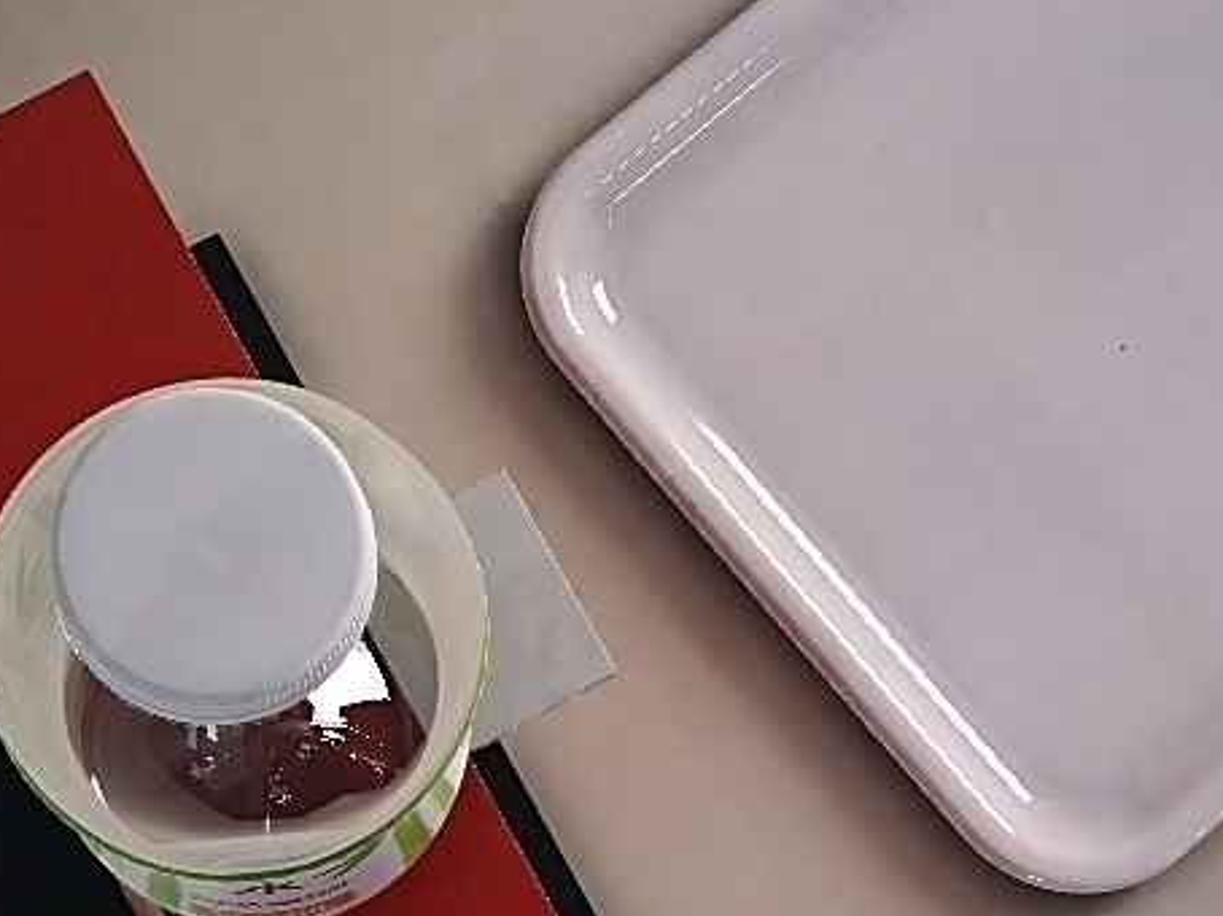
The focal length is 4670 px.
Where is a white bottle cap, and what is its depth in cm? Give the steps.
Position in the image: (262, 599)
Edge pixels: (212, 388), (212, 722)
Apparent span = 722 − 388 = 334 px
Real span ≈ 4.1 cm
Distance from the camera = focal length × real span / apparent span = 4670 × 4.1 / 334 = 57.3 cm
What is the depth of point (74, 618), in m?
0.566
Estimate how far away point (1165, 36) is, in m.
1.022
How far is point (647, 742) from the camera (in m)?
0.994
